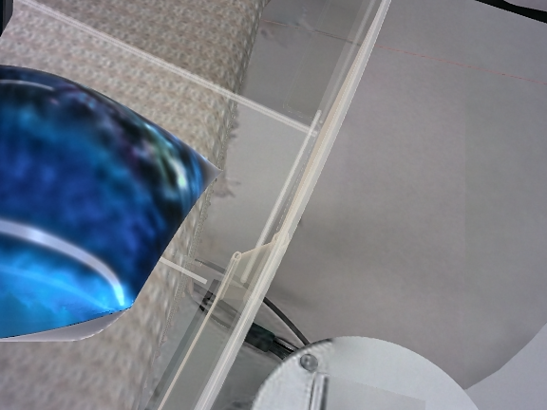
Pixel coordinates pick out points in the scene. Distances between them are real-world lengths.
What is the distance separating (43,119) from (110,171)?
1.6 centimetres

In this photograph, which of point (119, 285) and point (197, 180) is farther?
point (197, 180)

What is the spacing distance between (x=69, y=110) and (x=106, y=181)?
0.052 ft

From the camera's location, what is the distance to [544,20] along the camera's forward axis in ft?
1.78

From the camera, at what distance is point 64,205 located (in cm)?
15.9

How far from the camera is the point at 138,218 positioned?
164 mm

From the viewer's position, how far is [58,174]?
16.1 cm

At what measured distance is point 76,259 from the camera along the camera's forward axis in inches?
6.15

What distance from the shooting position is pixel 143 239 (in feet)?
0.54

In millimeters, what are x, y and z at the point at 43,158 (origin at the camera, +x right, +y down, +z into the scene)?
(-44, -9, 161)

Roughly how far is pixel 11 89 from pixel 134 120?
25 millimetres

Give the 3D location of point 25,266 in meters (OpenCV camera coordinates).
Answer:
(-0.045, 0.011, 0.154)

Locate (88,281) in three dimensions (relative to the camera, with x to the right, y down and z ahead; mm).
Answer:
(-34, 14, 156)

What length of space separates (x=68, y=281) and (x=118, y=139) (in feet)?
0.10

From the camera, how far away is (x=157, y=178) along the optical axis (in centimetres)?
17.1

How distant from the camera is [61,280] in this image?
0.15 meters

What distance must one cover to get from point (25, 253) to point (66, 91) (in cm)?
3.4

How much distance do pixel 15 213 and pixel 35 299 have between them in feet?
0.05

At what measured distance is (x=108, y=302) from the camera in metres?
0.16

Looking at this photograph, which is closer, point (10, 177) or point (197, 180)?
point (10, 177)
